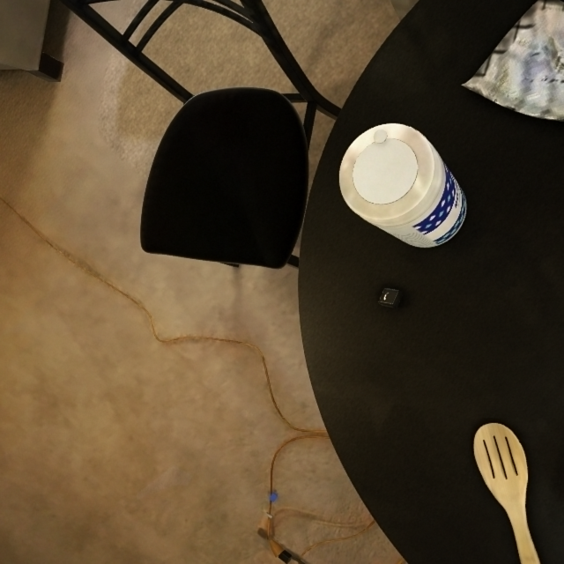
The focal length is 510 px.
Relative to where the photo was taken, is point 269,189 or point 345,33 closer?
point 269,189

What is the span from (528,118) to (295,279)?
1.051 m

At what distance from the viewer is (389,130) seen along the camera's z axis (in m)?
0.541

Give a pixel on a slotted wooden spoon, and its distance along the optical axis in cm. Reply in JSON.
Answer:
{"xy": [513, 505], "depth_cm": 63.6}

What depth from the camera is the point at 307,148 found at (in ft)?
4.052

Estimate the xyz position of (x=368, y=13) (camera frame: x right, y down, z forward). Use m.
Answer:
(0.273, -0.845, 1.608)

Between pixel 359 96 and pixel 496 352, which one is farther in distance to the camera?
pixel 359 96

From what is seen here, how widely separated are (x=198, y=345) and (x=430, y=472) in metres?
1.239

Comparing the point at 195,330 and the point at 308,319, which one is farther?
the point at 195,330

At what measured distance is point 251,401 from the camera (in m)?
1.711

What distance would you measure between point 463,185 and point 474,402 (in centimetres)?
29.4

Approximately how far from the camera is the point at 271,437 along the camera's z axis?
166.6 centimetres

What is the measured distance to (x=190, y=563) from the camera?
1781mm

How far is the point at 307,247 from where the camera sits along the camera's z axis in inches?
31.90

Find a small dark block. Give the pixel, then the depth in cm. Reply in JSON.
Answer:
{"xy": [390, 300], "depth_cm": 71.6}

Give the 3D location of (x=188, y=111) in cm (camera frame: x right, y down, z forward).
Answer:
(-24.3, -44.1, 132.0)

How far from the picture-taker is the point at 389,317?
2.428 ft

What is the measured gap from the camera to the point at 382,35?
1582mm

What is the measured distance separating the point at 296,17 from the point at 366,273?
1.316 metres
